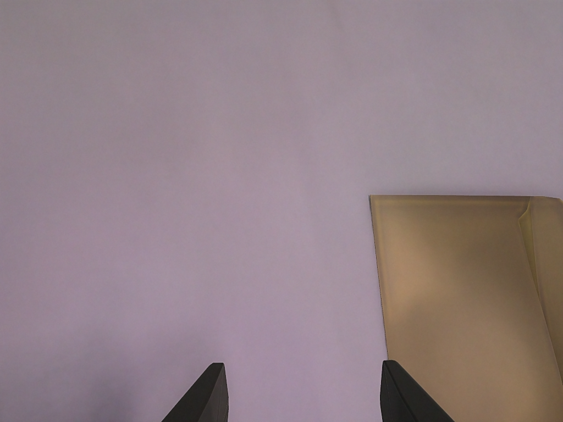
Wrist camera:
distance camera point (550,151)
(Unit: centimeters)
30.0 centimeters

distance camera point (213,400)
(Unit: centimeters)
8.9 centimeters

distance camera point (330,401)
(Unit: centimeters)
20.7 centimeters

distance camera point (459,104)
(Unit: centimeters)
28.2 centimeters

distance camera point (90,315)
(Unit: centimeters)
18.2 centimeters

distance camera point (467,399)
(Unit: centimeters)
22.3 centimeters

